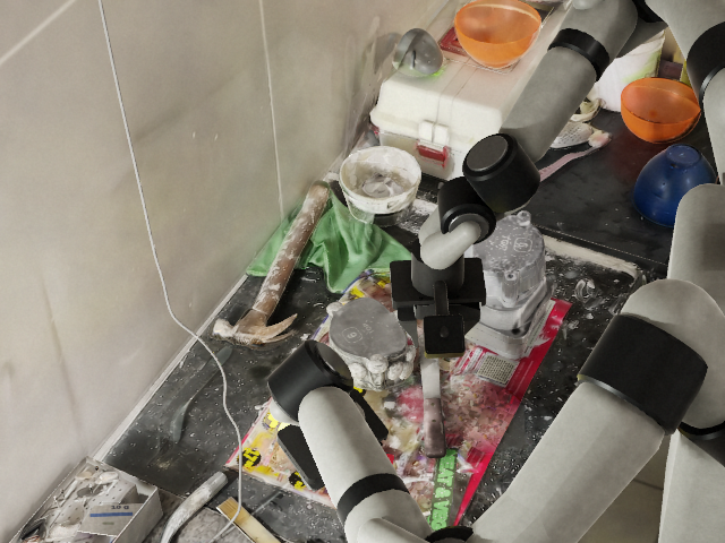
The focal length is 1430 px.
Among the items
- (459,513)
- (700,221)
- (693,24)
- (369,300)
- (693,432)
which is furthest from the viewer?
(369,300)

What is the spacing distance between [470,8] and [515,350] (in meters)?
0.557

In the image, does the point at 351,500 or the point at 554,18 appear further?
the point at 554,18

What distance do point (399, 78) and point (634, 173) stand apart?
0.382 metres

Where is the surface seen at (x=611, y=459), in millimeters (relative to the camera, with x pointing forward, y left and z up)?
(1095, -190, -144)

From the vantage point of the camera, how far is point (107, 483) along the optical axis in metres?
1.642

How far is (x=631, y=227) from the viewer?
2.029 m

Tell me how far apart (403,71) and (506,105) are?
15.5 cm

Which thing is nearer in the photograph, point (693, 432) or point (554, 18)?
point (693, 432)

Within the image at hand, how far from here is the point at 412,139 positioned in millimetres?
2059

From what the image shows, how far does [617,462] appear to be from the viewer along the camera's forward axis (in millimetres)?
1096

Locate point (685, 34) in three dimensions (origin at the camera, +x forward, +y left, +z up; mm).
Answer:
(1387, -313, 230)

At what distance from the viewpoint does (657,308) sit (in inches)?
43.73

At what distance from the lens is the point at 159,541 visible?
1.617 m

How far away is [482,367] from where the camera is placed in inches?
70.98

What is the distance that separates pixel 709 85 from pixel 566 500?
1.440 feet

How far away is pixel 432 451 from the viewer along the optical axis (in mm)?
1690
